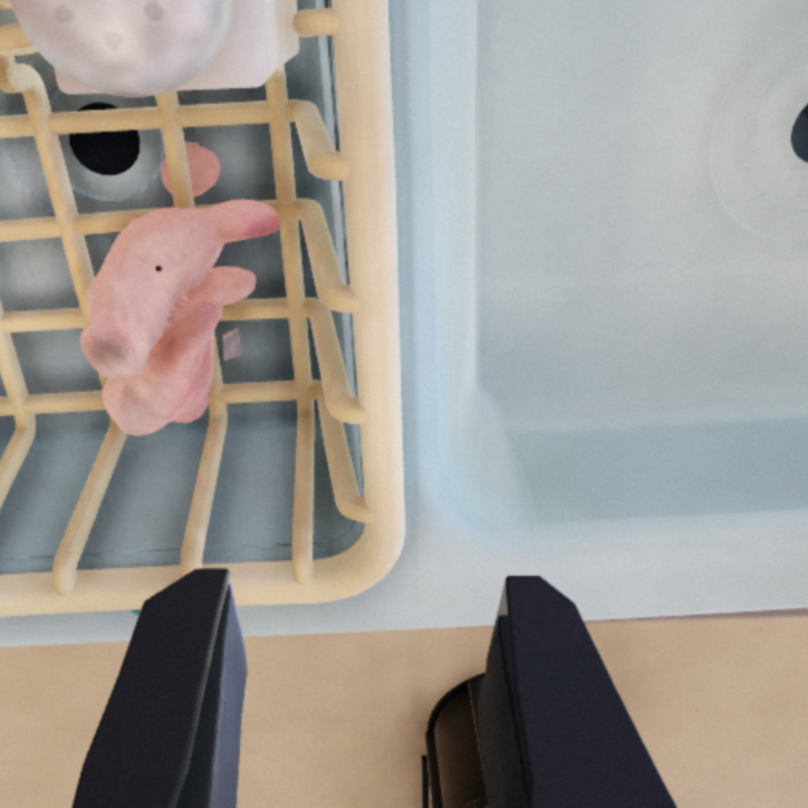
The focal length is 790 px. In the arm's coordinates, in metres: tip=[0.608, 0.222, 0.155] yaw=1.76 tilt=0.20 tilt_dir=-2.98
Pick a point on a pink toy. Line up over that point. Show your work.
Pink toy: pixel (164, 356)
Where the gripper would land: (354, 391)
Gap right in the picture ≈ -0.046 m
Gap up in the picture ≈ 0.000 m
Picture right, in the arm's axes = (cos(yaw), sin(yaw)) = (cos(1.76), sin(1.76)) = (-0.188, 0.982)
Picture up, in the arm's axes = (-sin(yaw), cos(yaw)) = (-0.982, -0.188)
Move = gap right * picture right + gap up * picture up = -0.046 * (-0.188, 0.982) + 0.000 * (-0.982, -0.188) = (0.009, -0.045) m
Target = tip + move = (0.608, 0.222) + (0.009, -0.045) = (0.617, 0.177) m
Distance to move = sqrt(0.009^2 + (-0.045)^2) = 0.046 m
Lined up to begin with (within 0.02 m)? 0.046 >= 0.02, so no
